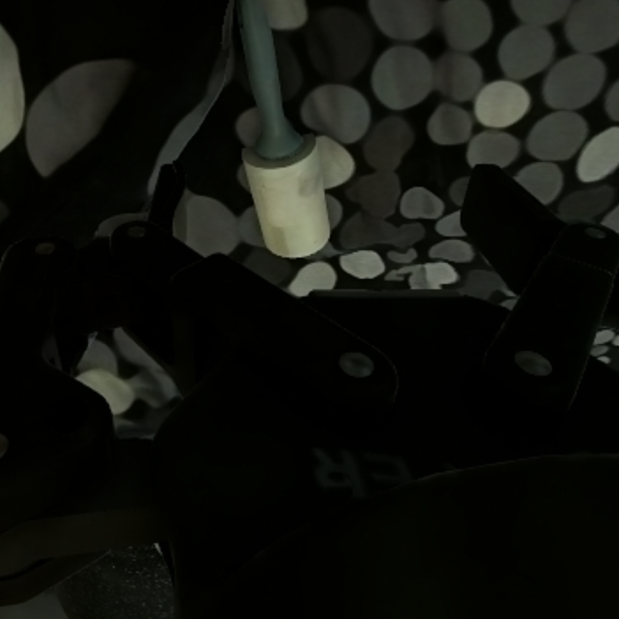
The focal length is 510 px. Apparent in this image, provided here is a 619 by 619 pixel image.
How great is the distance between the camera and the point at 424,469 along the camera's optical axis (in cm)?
7.4

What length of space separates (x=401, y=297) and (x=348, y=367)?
0.031 meters

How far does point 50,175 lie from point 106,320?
28.9 centimetres

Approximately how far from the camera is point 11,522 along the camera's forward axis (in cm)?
6.5

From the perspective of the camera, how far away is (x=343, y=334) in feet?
0.269

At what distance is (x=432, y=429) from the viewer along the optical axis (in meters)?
0.080

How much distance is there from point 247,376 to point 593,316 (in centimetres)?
5.6

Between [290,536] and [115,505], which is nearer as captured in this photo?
[290,536]

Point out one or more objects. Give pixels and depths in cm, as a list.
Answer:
- cream cylinder [283,208]: 41.9 cm

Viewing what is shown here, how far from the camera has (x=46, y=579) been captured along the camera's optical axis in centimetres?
7.7

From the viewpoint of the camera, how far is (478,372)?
0.089m

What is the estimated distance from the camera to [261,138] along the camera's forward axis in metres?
0.393

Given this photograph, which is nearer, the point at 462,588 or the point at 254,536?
the point at 462,588

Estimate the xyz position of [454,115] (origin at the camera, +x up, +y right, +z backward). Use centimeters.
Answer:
(15.9, 11.4, -41.6)

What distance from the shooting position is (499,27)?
36.9 centimetres

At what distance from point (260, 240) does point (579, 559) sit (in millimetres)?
463

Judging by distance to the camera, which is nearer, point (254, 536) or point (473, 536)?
point (473, 536)

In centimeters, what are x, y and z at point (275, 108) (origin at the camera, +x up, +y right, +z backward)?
(15.3, -2.6, -36.9)
